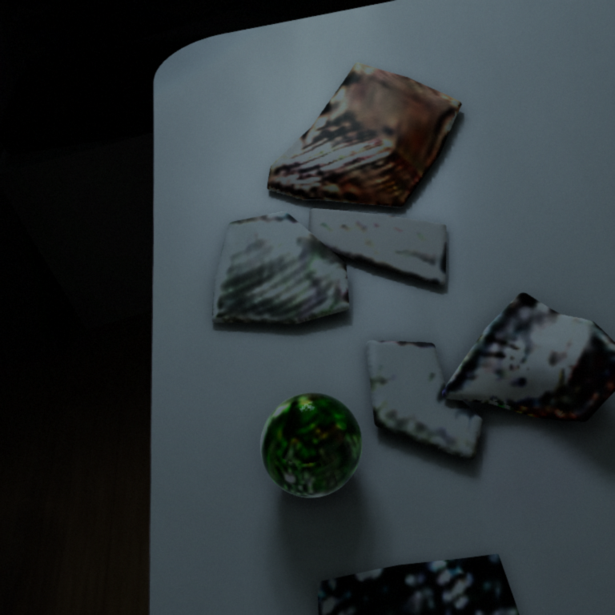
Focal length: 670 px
extra depth of point <331, 171> over the flat white shard seen at <416, 385>:
16.3 cm
depth reading for the brown striped slab seen at <346, 143>:
65.4 cm
the striped white slab seen at <300, 286> distance from lens:
54.3 cm
measured distance the green ball seen at <294, 438> to the brown striped slab seen at <346, 143>:
35.5 cm
